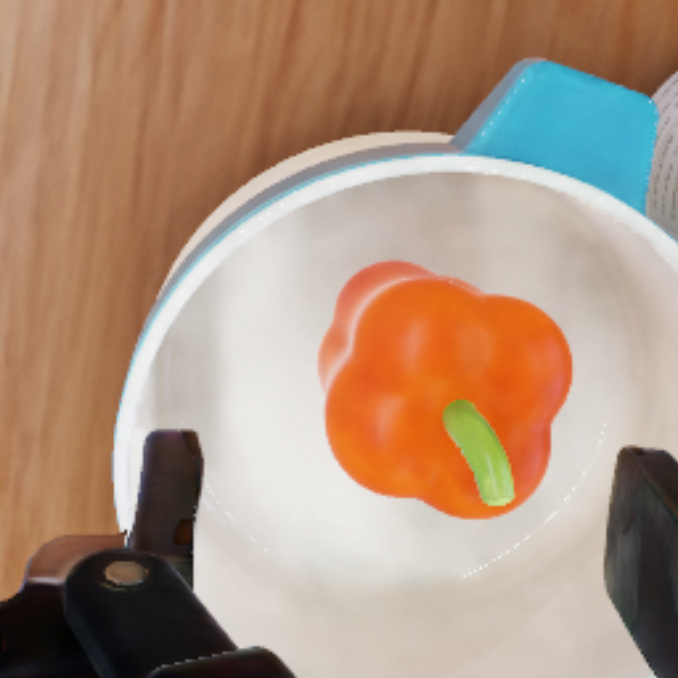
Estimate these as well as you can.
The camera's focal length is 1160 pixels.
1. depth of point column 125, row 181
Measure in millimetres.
It's about 265 millimetres away.
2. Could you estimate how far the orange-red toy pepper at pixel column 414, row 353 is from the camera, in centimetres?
The camera is 22.3 centimetres from the orange-red toy pepper at pixel column 414, row 353.
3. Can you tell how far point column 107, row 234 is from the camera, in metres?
I'd say 0.269 metres.
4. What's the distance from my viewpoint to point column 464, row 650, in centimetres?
28.0 centimetres or so.
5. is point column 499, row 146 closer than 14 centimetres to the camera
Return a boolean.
false
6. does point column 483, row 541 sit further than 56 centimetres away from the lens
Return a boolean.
false
